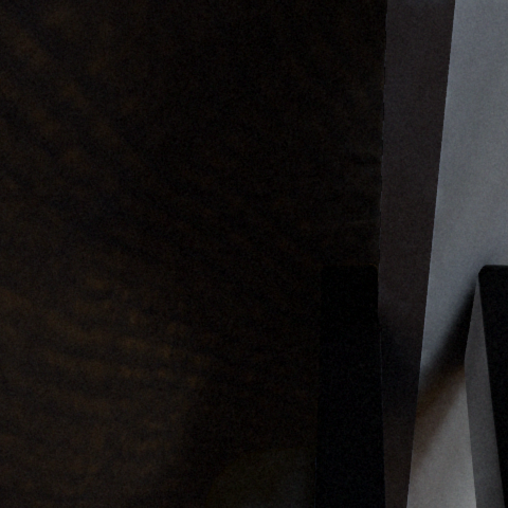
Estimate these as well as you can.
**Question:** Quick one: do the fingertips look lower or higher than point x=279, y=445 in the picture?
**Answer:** higher

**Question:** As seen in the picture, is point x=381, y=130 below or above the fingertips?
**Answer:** above

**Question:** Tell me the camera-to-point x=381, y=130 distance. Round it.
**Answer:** approximately 0.13 m

